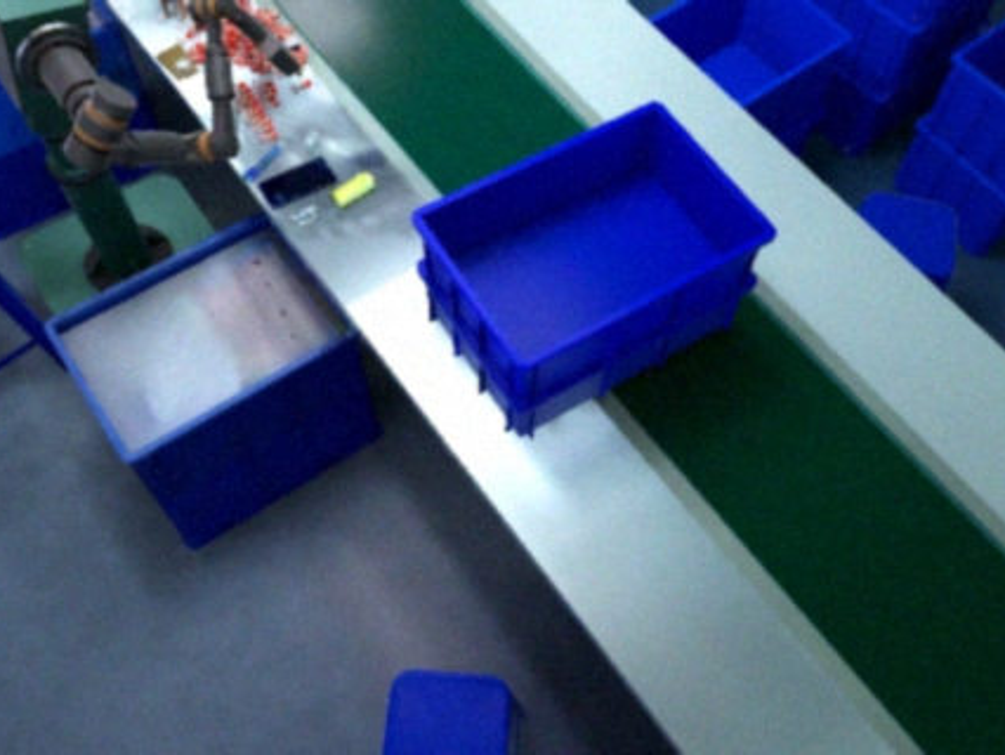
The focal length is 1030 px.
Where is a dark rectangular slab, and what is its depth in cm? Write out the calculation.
Pixel: (296, 180)
Opposite edges: (264, 197), (330, 169)
Span in pixels = sqrt((330 - 264)**2 + (197 - 169)**2) = 72 px
Real span ~ 17.1 cm
Distance from the camera = focal length * real span / span in pixels = 1030 * 17.1 / 72 = 244.6 cm
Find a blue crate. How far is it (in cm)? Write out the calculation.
Pixel: (649, 208)
Opposite edges: (449, 337), (733, 182)
Span in pixels = sqrt((733 - 449)**2 + (337 - 182)**2) = 324 px
Real span ~ 65.9 cm
Distance from the camera = focal length * real span / span in pixels = 1030 * 65.9 / 324 = 209.5 cm
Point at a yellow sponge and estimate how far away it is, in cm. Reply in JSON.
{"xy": [359, 189], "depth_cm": 247.7}
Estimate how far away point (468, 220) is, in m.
2.13
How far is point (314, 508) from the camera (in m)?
2.89
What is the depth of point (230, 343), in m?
2.52
